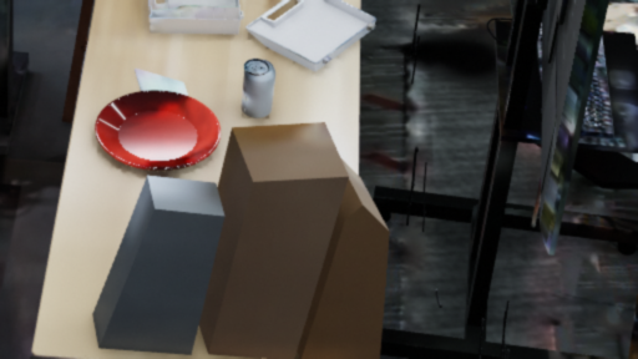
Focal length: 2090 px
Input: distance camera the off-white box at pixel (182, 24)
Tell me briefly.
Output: 458 cm or so.
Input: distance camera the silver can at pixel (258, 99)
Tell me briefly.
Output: 435 cm or so.
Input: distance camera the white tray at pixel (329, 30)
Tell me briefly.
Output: 466 cm or so.
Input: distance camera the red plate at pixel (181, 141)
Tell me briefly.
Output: 431 cm or so.
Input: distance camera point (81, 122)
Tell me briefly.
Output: 434 cm or so.
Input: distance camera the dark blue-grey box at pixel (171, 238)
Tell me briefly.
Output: 367 cm or so.
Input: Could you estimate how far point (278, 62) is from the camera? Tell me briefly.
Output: Maybe 455 cm.
